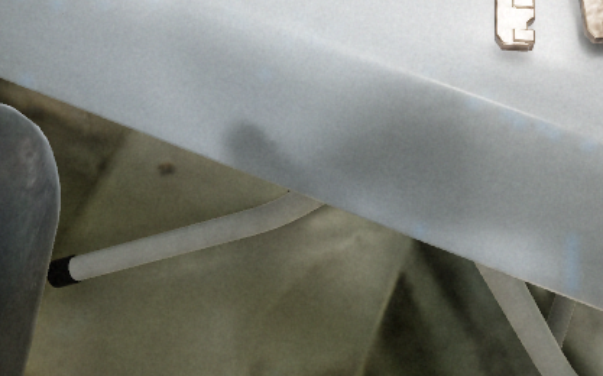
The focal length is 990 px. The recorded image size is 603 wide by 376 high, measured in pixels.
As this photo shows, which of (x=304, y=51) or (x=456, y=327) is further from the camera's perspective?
(x=456, y=327)

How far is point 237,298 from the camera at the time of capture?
0.904 metres

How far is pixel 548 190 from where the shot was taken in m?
0.135

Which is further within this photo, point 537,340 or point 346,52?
point 537,340

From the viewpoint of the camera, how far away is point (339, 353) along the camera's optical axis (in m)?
0.879

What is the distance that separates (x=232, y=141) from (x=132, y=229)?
0.789 meters

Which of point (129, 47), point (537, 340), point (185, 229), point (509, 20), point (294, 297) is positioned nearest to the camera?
point (509, 20)

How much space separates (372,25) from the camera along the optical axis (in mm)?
133

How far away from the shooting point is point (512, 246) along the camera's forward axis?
0.504ft

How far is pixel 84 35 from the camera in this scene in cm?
15.4

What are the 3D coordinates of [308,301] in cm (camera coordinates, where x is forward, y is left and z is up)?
(90.1, -0.7, -10.2)

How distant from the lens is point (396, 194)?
155 mm

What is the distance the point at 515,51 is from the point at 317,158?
39 millimetres

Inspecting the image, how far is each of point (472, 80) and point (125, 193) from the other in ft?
2.781

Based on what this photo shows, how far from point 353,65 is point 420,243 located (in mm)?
800

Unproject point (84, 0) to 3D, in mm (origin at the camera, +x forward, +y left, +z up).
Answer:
(145, 32, 27)

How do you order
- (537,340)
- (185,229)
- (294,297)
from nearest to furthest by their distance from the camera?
(537,340)
(185,229)
(294,297)

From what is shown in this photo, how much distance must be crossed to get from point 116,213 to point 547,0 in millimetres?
839

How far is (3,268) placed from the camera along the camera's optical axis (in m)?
0.078

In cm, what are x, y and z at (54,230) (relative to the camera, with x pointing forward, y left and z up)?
(9.1, 2.2, -0.4)

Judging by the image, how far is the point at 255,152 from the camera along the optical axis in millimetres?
164

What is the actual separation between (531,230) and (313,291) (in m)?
0.764

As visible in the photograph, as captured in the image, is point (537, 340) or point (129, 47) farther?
point (537, 340)
